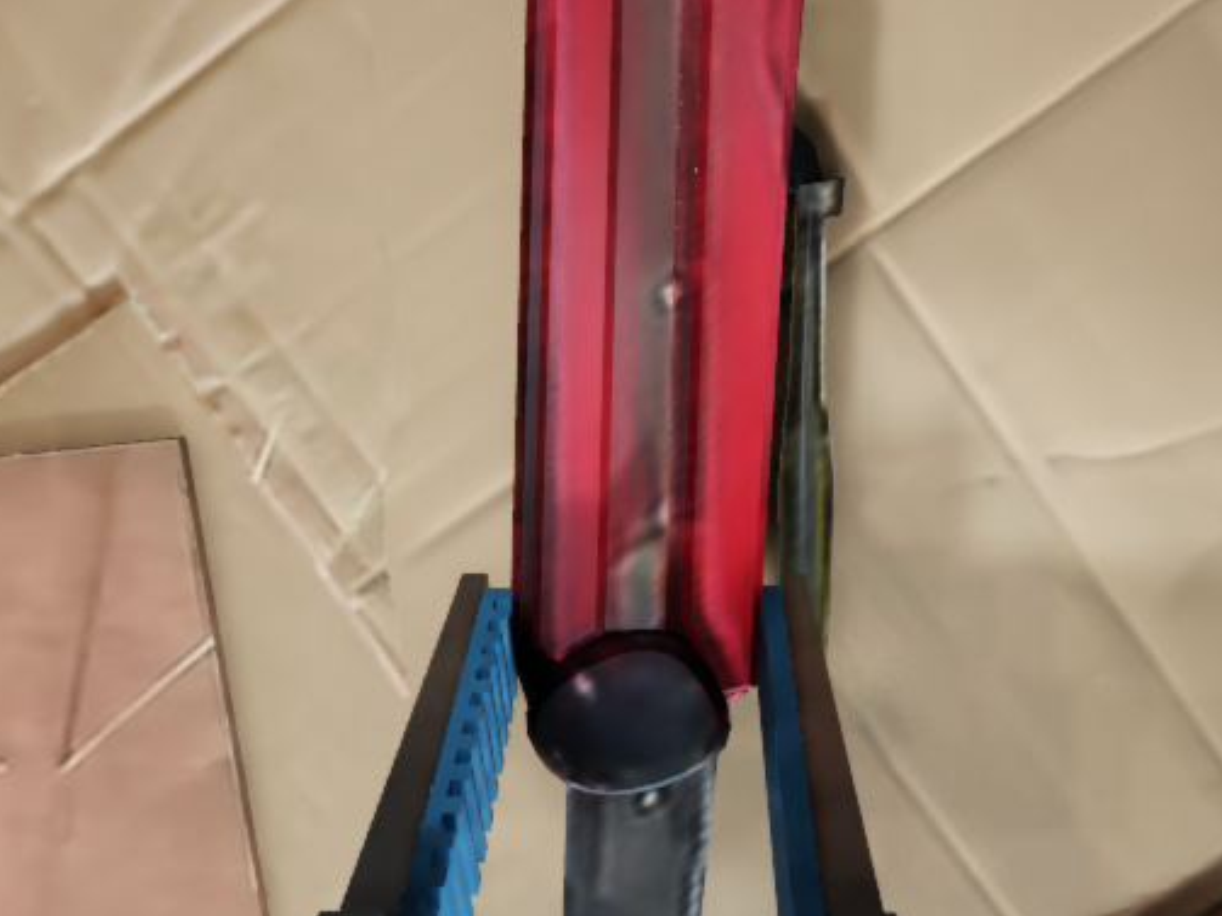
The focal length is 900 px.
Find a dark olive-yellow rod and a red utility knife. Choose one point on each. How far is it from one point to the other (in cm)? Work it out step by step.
Dark olive-yellow rod: pixel (802, 453), depth ≈ 20.5 cm
Red utility knife: pixel (620, 601), depth ≈ 12.4 cm
Offset in the image plane ≈ 3.9 cm
Depth offset = 20.5 − 12.4 = 8.1 cm
Distance = √(offset in the image plane² + depth offset²) = √(3.9² + 8.1²) = 9.0 cm
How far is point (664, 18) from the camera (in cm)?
11.3
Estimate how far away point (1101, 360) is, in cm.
21.2
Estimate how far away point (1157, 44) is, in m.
0.204
